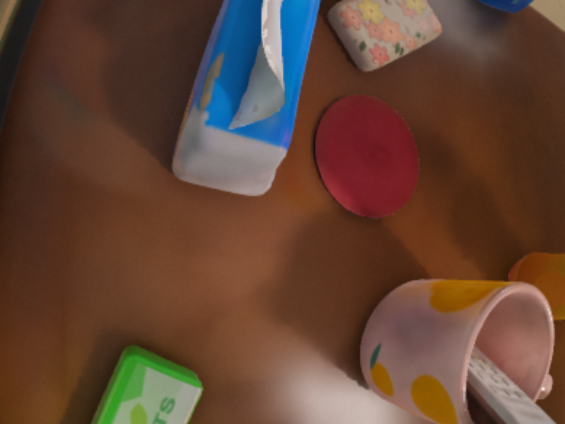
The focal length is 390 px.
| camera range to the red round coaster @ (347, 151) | 10.4 in |
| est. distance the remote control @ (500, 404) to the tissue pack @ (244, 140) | 7.0 in |
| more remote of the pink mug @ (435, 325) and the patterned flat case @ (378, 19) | The patterned flat case |
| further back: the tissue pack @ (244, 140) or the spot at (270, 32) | The tissue pack @ (244, 140) |
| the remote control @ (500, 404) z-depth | 6.2 in |
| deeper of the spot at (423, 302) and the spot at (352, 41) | The spot at (352, 41) |
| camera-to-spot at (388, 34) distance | 10.7 in |
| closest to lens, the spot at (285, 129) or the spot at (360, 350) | The spot at (285, 129) |
